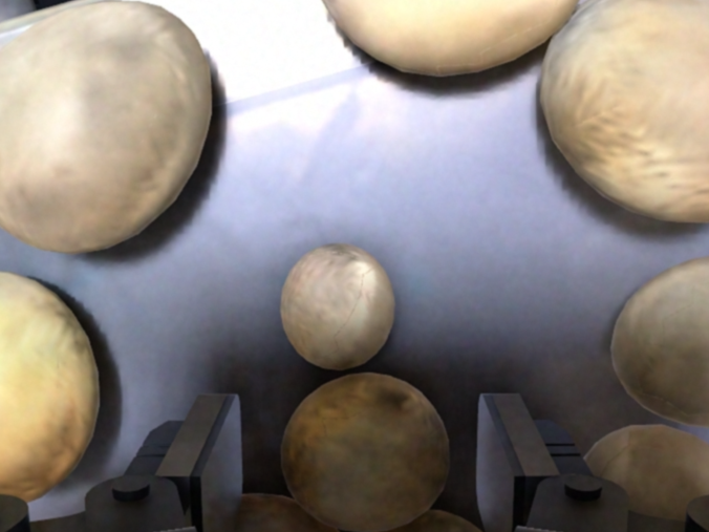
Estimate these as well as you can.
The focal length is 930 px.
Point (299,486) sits sixteen centimetres from the camera.
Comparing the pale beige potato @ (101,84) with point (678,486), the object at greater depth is point (678,486).
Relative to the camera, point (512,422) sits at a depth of fifteen centimetres.
